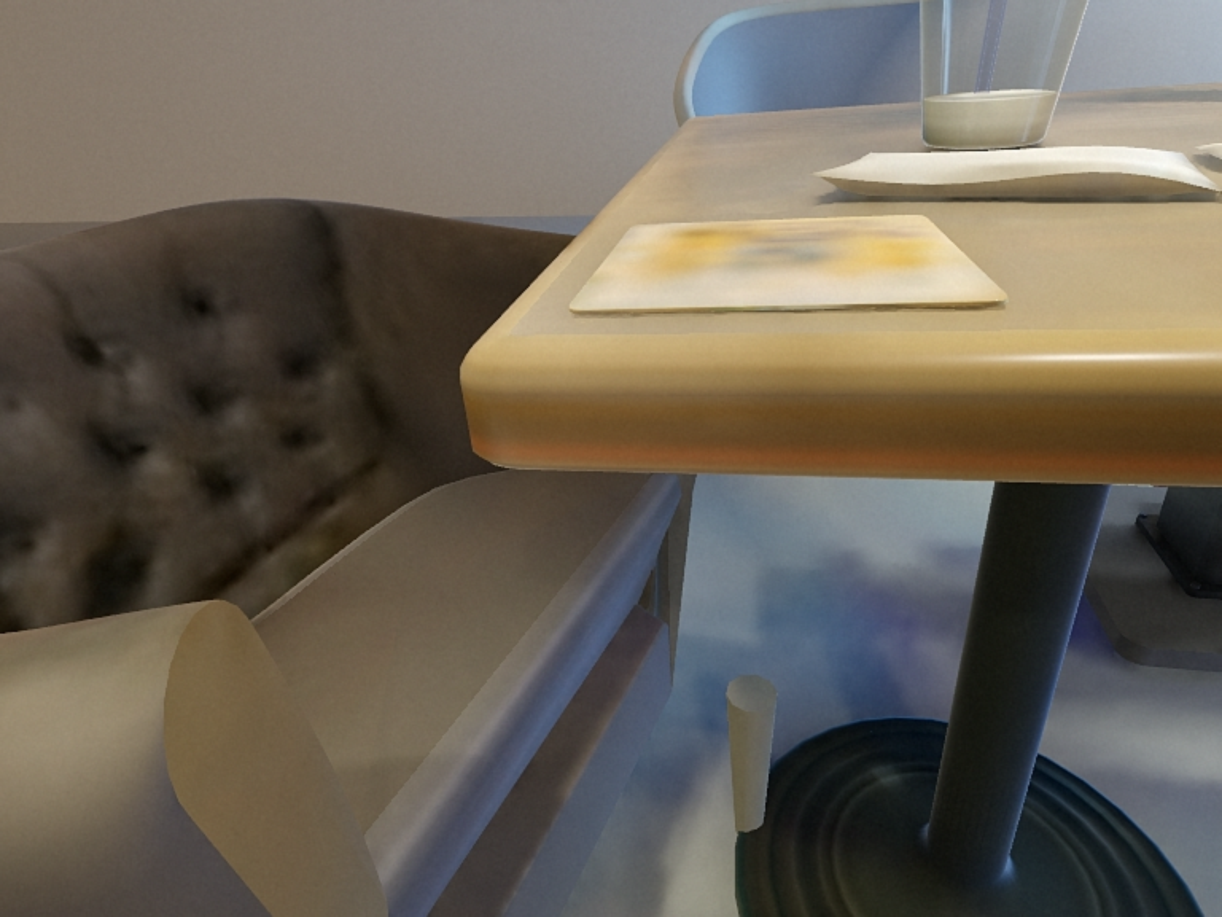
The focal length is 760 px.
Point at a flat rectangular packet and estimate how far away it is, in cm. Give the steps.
Pixel: (801, 274)
Edge pixels: (598, 267), (970, 260)
Size in the image = sqrt((970 - 598)^2 + (267 - 260)^2) = 372 px
Actual size: about 10.4 cm
Depth = focal length * actual size / size in the image = 760 * 10.4 / 372 = 21.2 cm
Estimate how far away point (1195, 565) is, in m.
1.054
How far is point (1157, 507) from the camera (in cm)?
123.1
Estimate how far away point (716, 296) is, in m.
0.192
